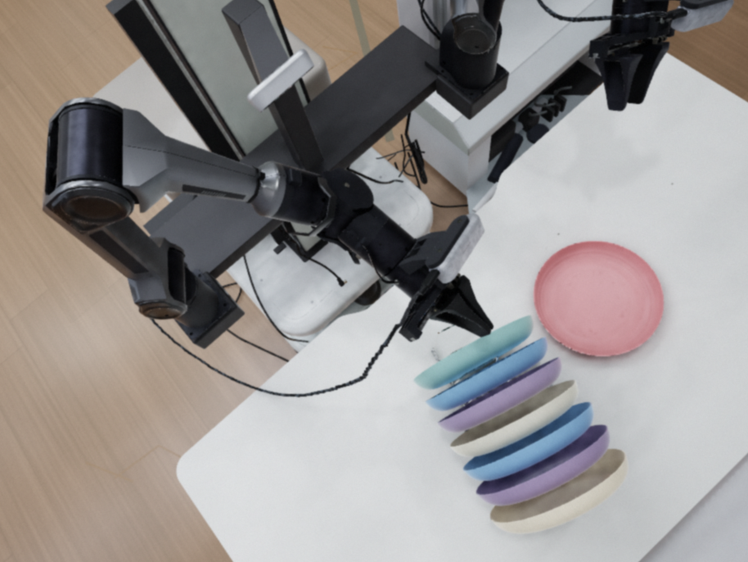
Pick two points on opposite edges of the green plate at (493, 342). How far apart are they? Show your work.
True size ~ 18.4 cm
Opposite edges: (418, 385), (533, 323)
Apparent size = sqrt((533 - 418)**2 + (385 - 323)**2) = 131 px
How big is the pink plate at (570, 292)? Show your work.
True size ~ 19.8 cm
Opposite edges: (598, 240), (598, 356)
Apparent size = 356 - 240 = 116 px
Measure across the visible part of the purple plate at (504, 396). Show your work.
True size ~ 17.9 cm
Opposite edges: (445, 430), (562, 367)
Apparent size = sqrt((562 - 445)**2 + (430 - 367)**2) = 133 px
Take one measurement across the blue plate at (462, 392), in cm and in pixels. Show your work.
True size ~ 17.9 cm
Opposite edges: (433, 408), (547, 347)
Apparent size = sqrt((547 - 433)**2 + (408 - 347)**2) = 129 px
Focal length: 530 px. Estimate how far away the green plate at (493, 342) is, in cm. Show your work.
Distance = focal length * true size / apparent size = 530 * 18.4 / 131 = 74.4 cm
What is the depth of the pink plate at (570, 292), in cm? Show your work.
Distance = focal length * true size / apparent size = 530 * 19.8 / 116 = 90.5 cm
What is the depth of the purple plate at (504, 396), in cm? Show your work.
Distance = focal length * true size / apparent size = 530 * 17.9 / 133 = 71.3 cm
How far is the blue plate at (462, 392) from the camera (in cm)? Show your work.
Distance = focal length * true size / apparent size = 530 * 17.9 / 129 = 73.5 cm
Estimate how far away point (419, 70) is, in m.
0.953
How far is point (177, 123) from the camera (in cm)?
121.2
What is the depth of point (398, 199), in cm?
136.1
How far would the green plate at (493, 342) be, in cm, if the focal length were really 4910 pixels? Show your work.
Distance = focal length * true size / apparent size = 4910 * 18.4 / 131 = 689.6 cm
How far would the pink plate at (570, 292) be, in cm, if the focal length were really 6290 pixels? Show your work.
Distance = focal length * true size / apparent size = 6290 * 19.8 / 116 = 1073.6 cm
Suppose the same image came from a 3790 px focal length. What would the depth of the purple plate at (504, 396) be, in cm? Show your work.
Distance = focal length * true size / apparent size = 3790 * 17.9 / 133 = 510.1 cm
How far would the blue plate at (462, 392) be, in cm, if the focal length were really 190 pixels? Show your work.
Distance = focal length * true size / apparent size = 190 * 17.9 / 129 = 26.4 cm
